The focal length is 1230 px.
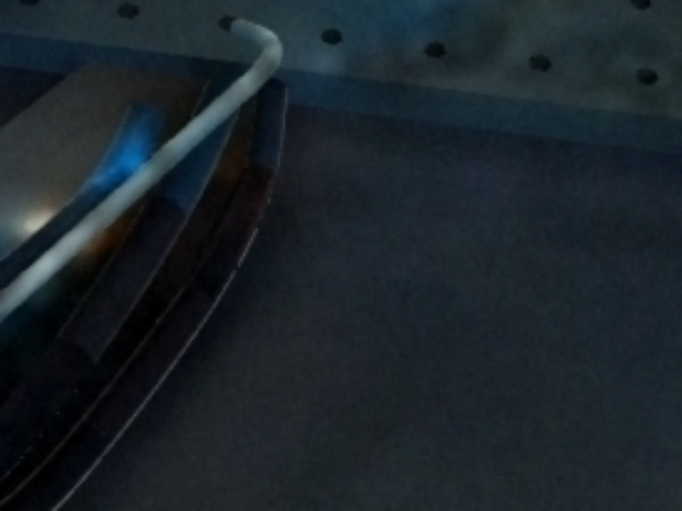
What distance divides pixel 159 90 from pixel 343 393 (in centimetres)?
8.8

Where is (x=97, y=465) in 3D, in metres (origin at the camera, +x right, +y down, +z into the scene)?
(-0.049, 0.042, 0.246)

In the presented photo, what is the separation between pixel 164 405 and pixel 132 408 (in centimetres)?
1.4

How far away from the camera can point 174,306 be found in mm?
257

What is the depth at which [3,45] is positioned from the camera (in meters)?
0.29

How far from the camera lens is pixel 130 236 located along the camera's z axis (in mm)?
258

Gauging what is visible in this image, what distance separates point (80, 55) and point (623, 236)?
13.6 cm

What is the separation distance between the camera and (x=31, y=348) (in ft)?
0.83

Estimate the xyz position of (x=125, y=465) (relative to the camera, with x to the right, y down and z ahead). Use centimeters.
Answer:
(-4.4, 4.2, 24.7)

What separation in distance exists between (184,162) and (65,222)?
1.16 inches

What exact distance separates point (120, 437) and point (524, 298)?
95 millimetres

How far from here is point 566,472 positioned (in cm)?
25.9

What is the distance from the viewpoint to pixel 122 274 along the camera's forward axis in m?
0.25

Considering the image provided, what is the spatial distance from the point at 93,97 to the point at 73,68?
0.01 meters

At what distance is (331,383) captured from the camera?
0.26 m

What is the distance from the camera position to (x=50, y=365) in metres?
0.24

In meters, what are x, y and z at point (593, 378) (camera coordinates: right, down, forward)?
(0.053, 0.026, 0.272)

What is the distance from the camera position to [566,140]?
1.012 ft
